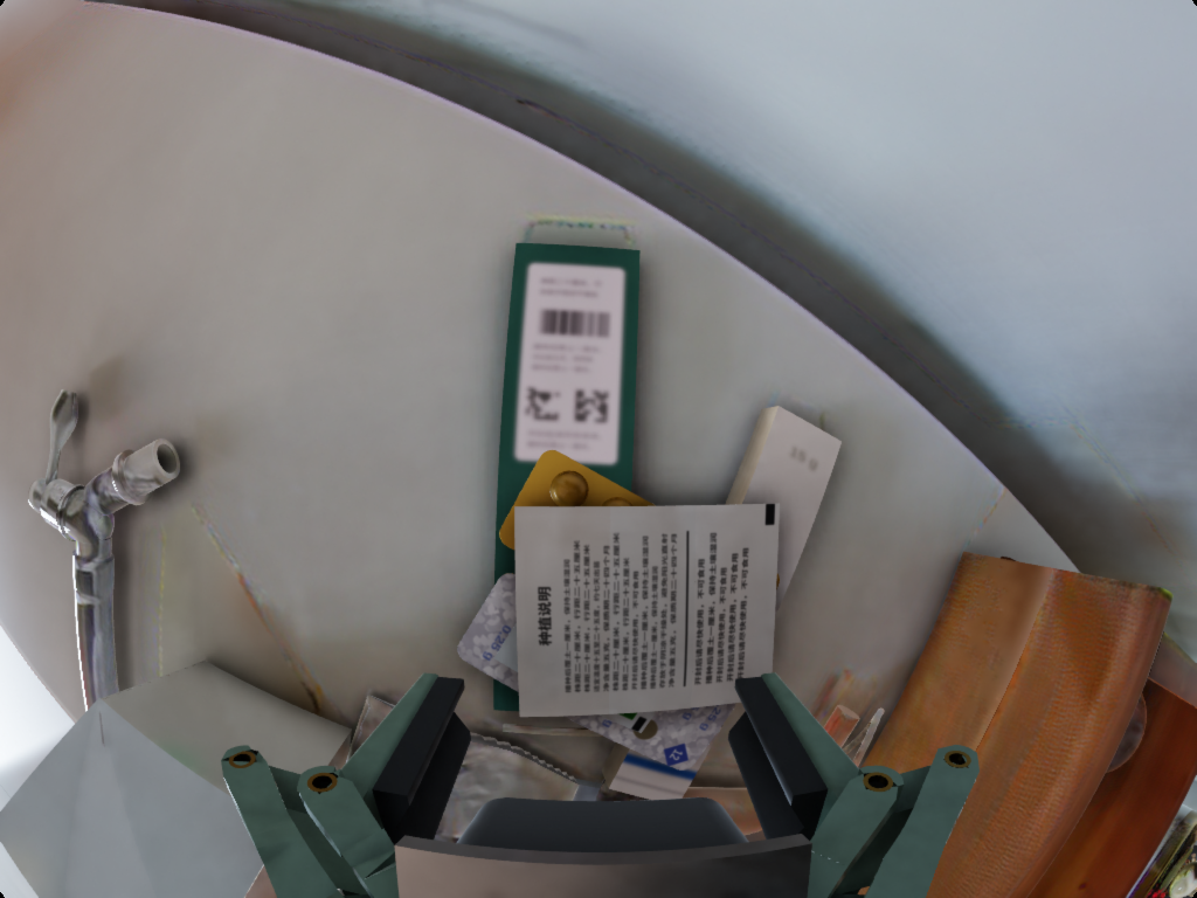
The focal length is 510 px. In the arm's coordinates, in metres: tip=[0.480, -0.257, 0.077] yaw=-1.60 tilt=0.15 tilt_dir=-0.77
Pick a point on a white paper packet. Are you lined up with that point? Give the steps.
White paper packet: pixel (706, 630)
Going straight down, the gripper lands at: (590, 654)
Gap right in the picture ≈ 0.043 m
Gap up in the picture ≈ 0.006 m
Picture right, in the arm's axes = (cos(yaw), sin(yaw)) = (cos(-1.60), sin(-1.60)) = (-0.029, -1.000)
Picture up, in the arm's axes = (-sin(yaw), cos(yaw)) = (1.000, -0.029)
Move = gap right × picture right + gap up × picture up = 0.043 × (-0.029, -1.000) + 0.006 × (1.000, -0.029) = (0.005, -0.043) m
Target = tip + move = (0.480, -0.257) + (0.005, -0.043) = (0.485, -0.300) m
Distance to move = √(0.005² + (-0.043)²) = 0.043 m
Lined up (within 0.02 m)? 0.043 ≥ 0.02, so no
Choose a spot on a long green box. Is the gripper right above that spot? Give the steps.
Long green box: pixel (583, 412)
Going straight down, the gripper lands at: (590, 654)
Gap right in the picture ≈ -0.002 m
Gap up in the picture ≈ 0.087 m
Picture right, in the arm's axes = (cos(yaw), sin(yaw)) = (cos(-1.60), sin(-1.60)) = (-0.029, -1.000)
Picture up, in the arm's axes = (-sin(yaw), cos(yaw)) = (1.000, -0.029)
Move = gap right × picture right + gap up × picture up = -0.002 × (-0.029, -1.000) + 0.087 × (1.000, -0.029) = (0.087, -0.001) m
Target = tip + move = (0.480, -0.257) + (0.087, -0.001) = (0.567, -0.258) m
Distance to move = √(0.087² + (-0.001)²) = 0.087 m
Lined up (within 0.02 m)? 0.087 ≥ 0.02, so no
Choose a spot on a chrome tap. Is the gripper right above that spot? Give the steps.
Chrome tap: pixel (71, 519)
Going straight down, the gripper lands at: (590, 654)
Gap right in the picture ≈ -0.246 m
Gap up in the picture ≈ 0.040 m
Picture right, in the arm's axes = (cos(yaw), sin(yaw)) = (cos(-1.60), sin(-1.60)) = (-0.029, -1.000)
Picture up, in the arm's axes = (-sin(yaw), cos(yaw)) = (1.000, -0.029)
Move = gap right × picture right + gap up × picture up = -0.246 × (-0.029, -1.000) + 0.040 × (1.000, -0.029) = (0.047, 0.245) m
Target = tip + move = (0.480, -0.257) + (0.047, 0.245) = (0.527, -0.012) m
Distance to move = √(0.047² + 0.245²) = 0.249 m
Lined up (within 0.02 m)? 0.249 ≥ 0.02, so no
